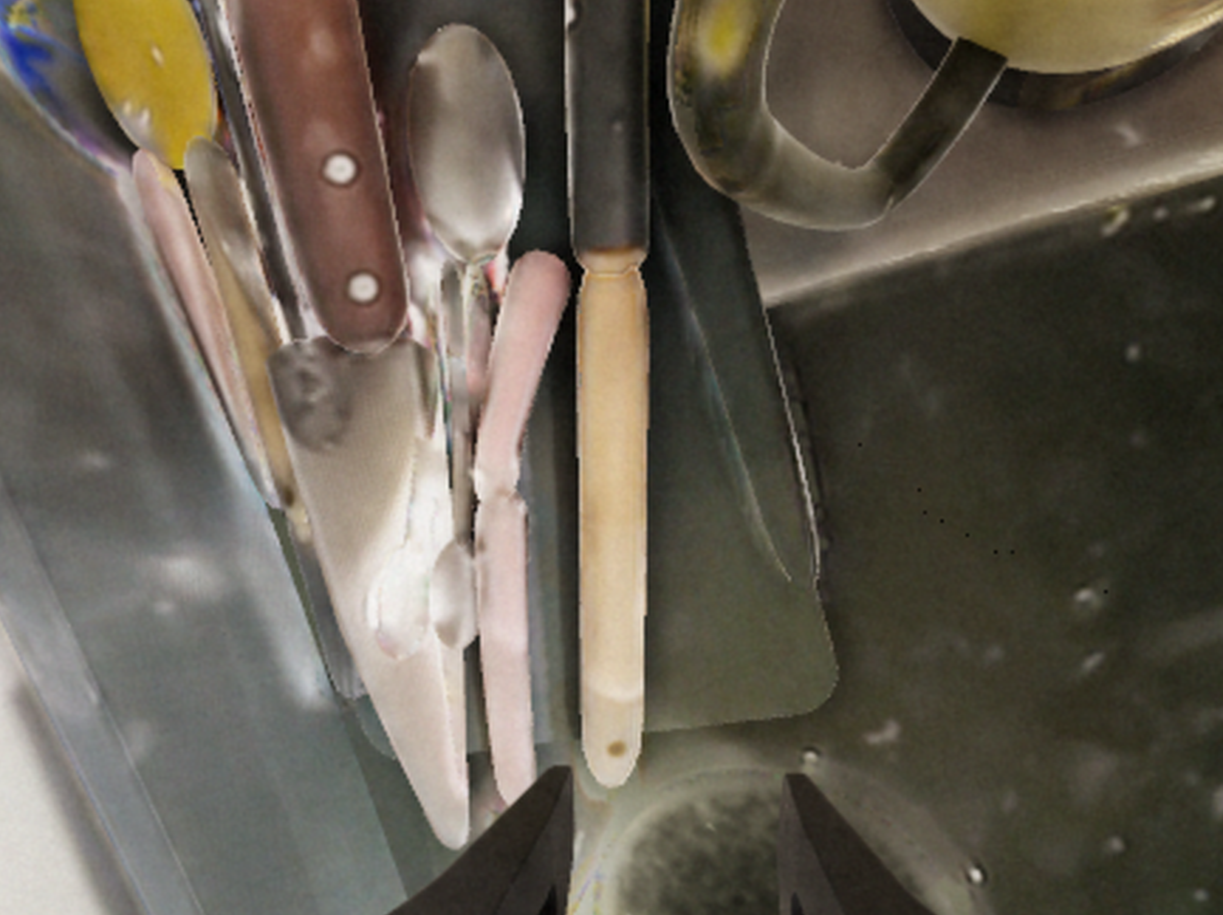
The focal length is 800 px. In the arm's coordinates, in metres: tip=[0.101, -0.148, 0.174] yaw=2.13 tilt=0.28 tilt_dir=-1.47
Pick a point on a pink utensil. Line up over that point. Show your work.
Pink utensil: at (151, 176)
Going straight down, the gripper lands at: (786, 561)
Offset right in the image ≈ -0.191 m
Offset up in the image ≈ 0.095 m
Image right, in the arm's axes = (cos(yaw), sin(yaw)) = (cos(2.13), sin(2.13)) = (-0.531, 0.848)
Image up, in the arm's axes = (-sin(yaw), cos(yaw)) = (-0.848, -0.531)
Move = offset right * image right + offset up * image up = -0.191 * (-0.531, 0.848) + 0.095 * (-0.848, -0.531) = (0.021, -0.212) m
Goal = tip + move = (0.101, -0.148) + (0.021, -0.212) = (0.122, -0.360) m
Distance to move = sqrt(0.021^2 + (-0.212)^2) = 0.213 m
Lined up to begin with (within 0.02 m)? 0.213 >= 0.02, so no
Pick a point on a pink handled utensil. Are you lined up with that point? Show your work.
Pink handled utensil: at (515, 769)
Going straight down, the gripper lands at: (786, 561)
Offset right in the image ≈ -0.080 m
Offset up in the image ≈ -0.079 m
Image right, in the arm's axes = (cos(yaw), sin(yaw)) = (cos(2.13), sin(2.13)) = (-0.531, 0.848)
Image up, in the arm's axes = (-sin(yaw), cos(yaw)) = (-0.848, -0.531)
Move = offset right * image right + offset up * image up = -0.080 * (-0.531, 0.848) + (-0.079) * (-0.848, -0.531) = (0.109, -0.026) m
Goal = tip + move = (0.101, -0.148) + (0.109, -0.026) = (0.210, -0.174) m
Distance to move = sqrt(0.109^2 + (-0.026)^2) = 0.112 m
Lined up (within 0.02 m)? 0.112 >= 0.02, so no
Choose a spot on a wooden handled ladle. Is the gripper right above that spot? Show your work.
Wooden handled ladle: at (611, 193)
Going straight down, the gripper lands at: (786, 561)
Offset right in the image ≈ -0.046 m
Offset up in the image ≈ 0.089 m
Image right, in the arm's axes = (cos(yaw), sin(yaw)) = (cos(2.13), sin(2.13)) = (-0.531, 0.848)
Image up, in the arm's axes = (-sin(yaw), cos(yaw)) = (-0.848, -0.531)
Move = offset right * image right + offset up * image up = -0.046 * (-0.531, 0.848) + 0.089 * (-0.848, -0.531) = (-0.051, -0.086) m
Goal = tip + move = (0.101, -0.148) + (-0.051, -0.086) = (0.050, -0.234) m
Distance to move = sqrt((-0.051)^2 + (-0.086)^2) = 0.100 m
Lined up (within 0.02 m)? 0.100 >= 0.02, so no
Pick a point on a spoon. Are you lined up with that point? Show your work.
Spoon: at (475, 136)
Going straight down, the gripper lands at: (786, 561)
Offset right in the image ≈ -0.089 m
Offset up in the image ≈ 0.104 m
Image right, in the arm's axes = (cos(yaw), sin(yaw)) = (cos(2.13), sin(2.13)) = (-0.531, 0.848)
Image up, in the arm's axes = (-sin(yaw), cos(yaw)) = (-0.848, -0.531)
Move = offset right * image right + offset up * image up = -0.089 * (-0.531, 0.848) + 0.104 * (-0.848, -0.531) = (-0.041, -0.131) m
Goal = tip + move = (0.101, -0.148) + (-0.041, -0.131) = (0.060, -0.279) m
Distance to move = sqrt((-0.041)^2 + (-0.131)^2) = 0.137 m
Lined up (within 0.02 m)? 0.137 >= 0.02, so no
